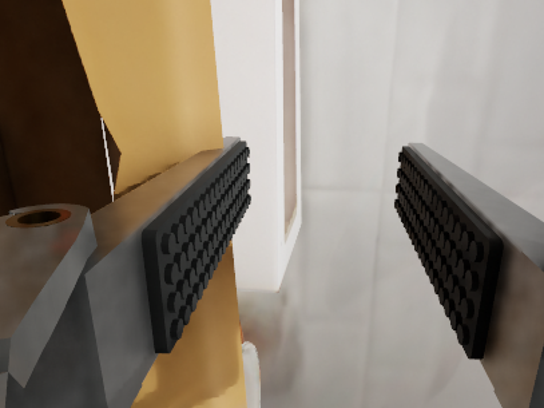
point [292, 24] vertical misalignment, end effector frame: Up by 61 mm.
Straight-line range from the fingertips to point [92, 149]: 132 mm.
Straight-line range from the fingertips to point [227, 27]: 162 mm.
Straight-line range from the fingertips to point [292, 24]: 265 mm.
